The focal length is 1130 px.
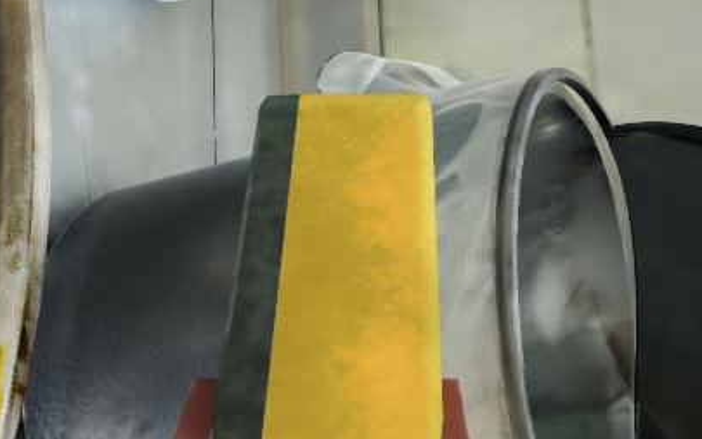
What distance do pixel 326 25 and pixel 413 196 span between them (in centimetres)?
48.7

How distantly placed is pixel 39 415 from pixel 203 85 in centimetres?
20.2

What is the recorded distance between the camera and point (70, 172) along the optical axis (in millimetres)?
433

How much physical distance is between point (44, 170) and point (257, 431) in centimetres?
28.1

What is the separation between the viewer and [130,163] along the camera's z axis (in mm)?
471

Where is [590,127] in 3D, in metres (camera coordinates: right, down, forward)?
(0.093, -0.036, 0.435)

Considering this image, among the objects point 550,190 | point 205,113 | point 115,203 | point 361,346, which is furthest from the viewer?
point 205,113

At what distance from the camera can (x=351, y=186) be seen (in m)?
0.125

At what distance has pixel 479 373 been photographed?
0.305 m

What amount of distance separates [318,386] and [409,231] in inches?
0.89

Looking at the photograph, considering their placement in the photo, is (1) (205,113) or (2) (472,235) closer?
(2) (472,235)

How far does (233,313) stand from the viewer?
11.2 centimetres

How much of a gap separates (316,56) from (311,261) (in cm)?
49.0

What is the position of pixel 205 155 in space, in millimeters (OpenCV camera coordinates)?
(-67, -30, 527)

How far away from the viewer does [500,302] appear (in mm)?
307

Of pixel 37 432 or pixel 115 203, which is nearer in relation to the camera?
pixel 37 432

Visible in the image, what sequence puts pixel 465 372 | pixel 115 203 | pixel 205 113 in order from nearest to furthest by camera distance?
1. pixel 465 372
2. pixel 115 203
3. pixel 205 113

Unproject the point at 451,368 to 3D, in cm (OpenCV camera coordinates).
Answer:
(2.7, 4.0, 30.7)

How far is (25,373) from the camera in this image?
34.4 centimetres

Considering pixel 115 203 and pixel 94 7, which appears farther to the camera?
pixel 94 7

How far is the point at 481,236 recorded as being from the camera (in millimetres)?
317

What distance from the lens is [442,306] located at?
314 millimetres

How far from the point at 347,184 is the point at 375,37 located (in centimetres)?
48.1
